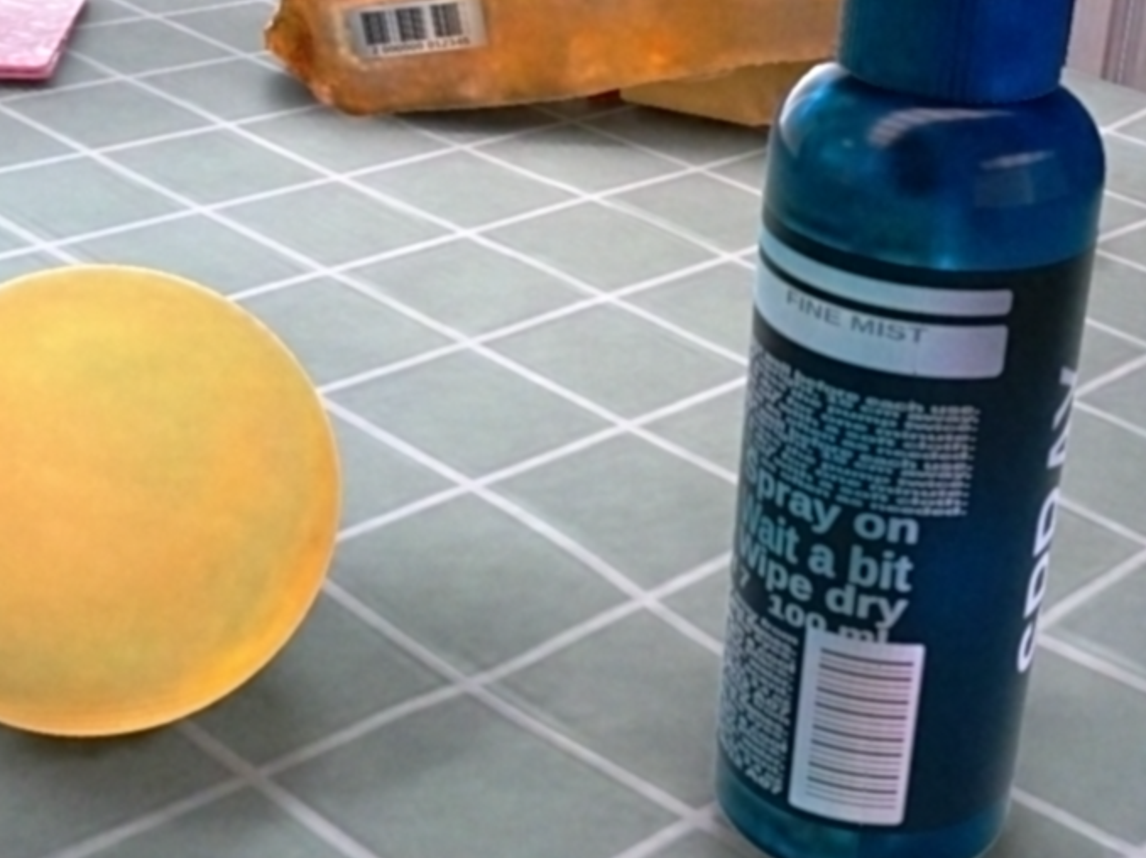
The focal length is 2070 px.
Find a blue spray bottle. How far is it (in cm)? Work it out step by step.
Pixel: (871, 402)
Edge pixels: (747, 379), (1069, 414)
Apparent size = √((1069 - 747)² + (414 - 379)²) = 324 px
Physical size ≈ 3.9 cm
Depth = focal length × physical size / apparent size = 2070 × 3.9 / 324 = 24.9 cm
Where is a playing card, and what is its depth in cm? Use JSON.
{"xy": [29, 27], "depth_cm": 56.7}
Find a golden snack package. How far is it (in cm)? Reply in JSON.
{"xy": [404, 36], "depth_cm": 52.9}
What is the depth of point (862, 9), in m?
0.234
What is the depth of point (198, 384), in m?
0.260
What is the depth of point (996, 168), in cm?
23.0
